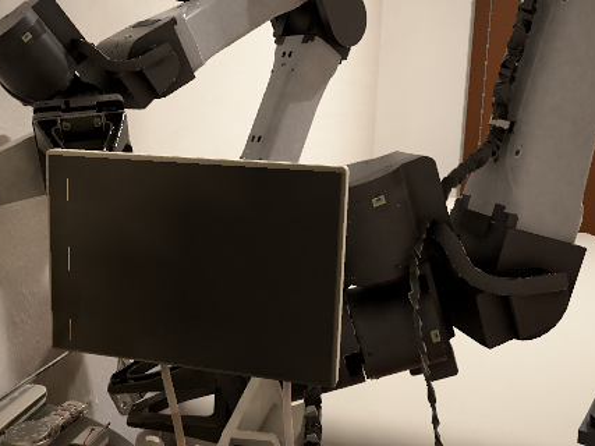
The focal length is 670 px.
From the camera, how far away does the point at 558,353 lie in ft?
4.03

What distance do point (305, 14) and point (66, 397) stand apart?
19.76 inches

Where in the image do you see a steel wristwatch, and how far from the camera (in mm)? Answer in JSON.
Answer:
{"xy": [41, 436], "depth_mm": 515}

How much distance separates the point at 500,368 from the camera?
114.2 cm

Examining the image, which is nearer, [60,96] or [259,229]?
[259,229]

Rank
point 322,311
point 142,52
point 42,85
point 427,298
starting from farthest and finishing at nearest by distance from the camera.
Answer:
point 142,52
point 42,85
point 427,298
point 322,311

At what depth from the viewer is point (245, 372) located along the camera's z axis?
23.6 centimetres

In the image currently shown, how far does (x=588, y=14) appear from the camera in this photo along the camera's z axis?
1.251 feet

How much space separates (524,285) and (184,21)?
393 millimetres

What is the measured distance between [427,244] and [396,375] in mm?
751

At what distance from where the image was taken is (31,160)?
1.629 ft

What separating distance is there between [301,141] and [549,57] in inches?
15.02

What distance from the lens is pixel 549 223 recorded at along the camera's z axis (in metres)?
0.39

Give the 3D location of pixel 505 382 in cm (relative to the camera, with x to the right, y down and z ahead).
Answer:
(33.6, 25.8, 108.3)

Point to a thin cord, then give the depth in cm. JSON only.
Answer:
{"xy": [174, 414], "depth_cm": 26.0}

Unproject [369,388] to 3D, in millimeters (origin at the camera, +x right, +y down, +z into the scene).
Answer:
(113, 257, 1039)

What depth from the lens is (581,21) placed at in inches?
15.01

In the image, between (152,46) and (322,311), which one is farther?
(152,46)

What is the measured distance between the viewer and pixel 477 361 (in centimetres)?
117.0
